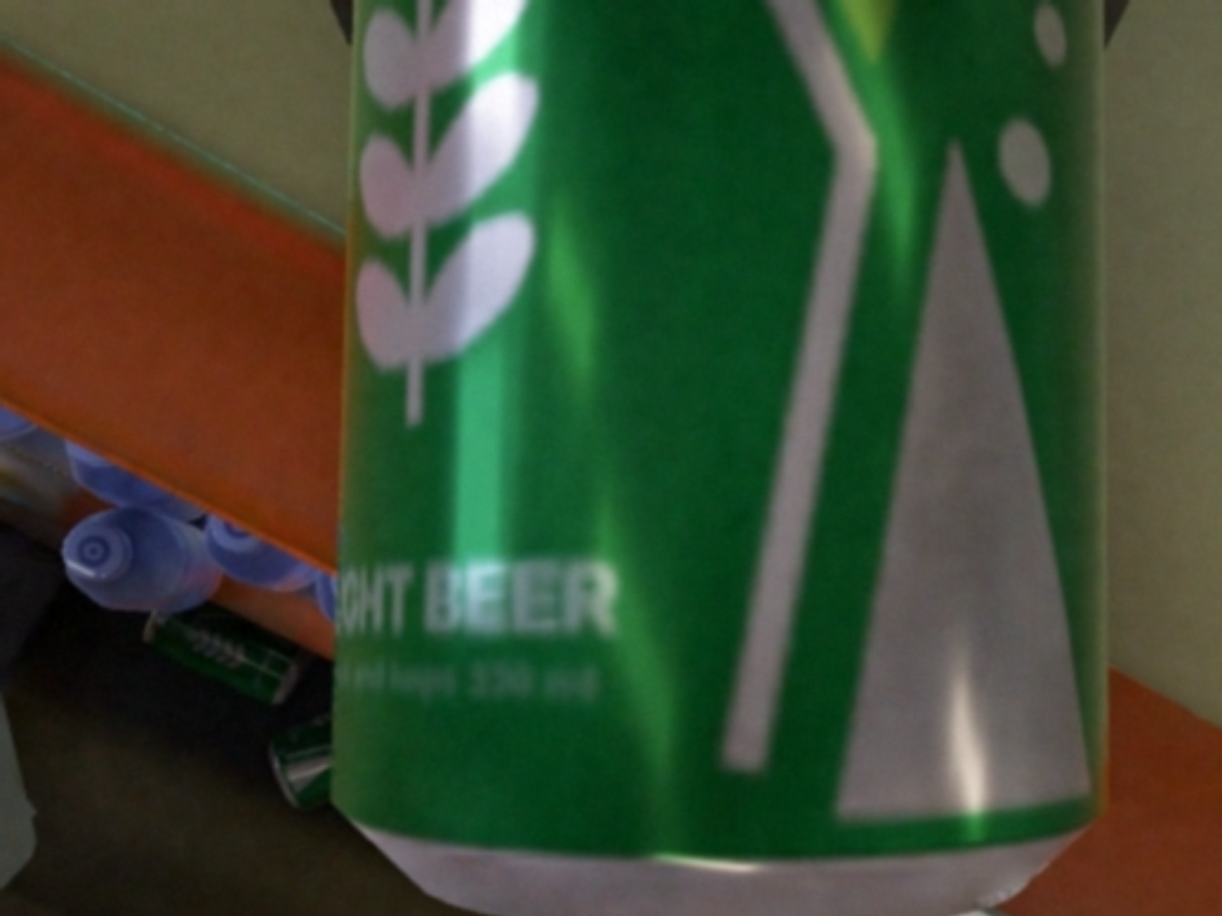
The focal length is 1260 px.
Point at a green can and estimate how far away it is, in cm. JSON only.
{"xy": [841, 509], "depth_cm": 7.7}
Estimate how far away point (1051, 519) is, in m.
0.09
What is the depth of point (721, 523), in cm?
7.6
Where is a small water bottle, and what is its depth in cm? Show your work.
Position in the image: (123, 573)
Opposite edges: (142, 508), (142, 609)
Apparent size = 609 − 508 = 101 px
Actual size ≈ 6.0 cm
Distance from the camera = focal length × actual size / apparent size = 1260 × 6.0 / 101 = 74.9 cm
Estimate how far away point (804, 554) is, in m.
0.08
